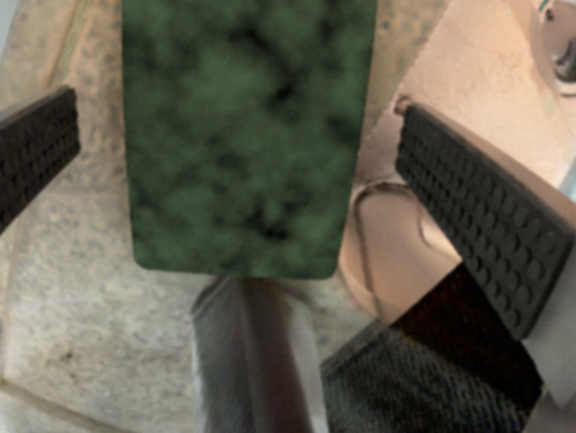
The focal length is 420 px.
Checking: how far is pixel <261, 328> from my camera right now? 5.5 inches
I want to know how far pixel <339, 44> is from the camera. 4.2 inches
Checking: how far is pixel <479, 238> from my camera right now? 2.9 inches
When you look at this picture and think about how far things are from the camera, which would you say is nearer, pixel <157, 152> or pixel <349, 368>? Pixel <157, 152>
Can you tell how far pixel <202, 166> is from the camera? 4.8 inches
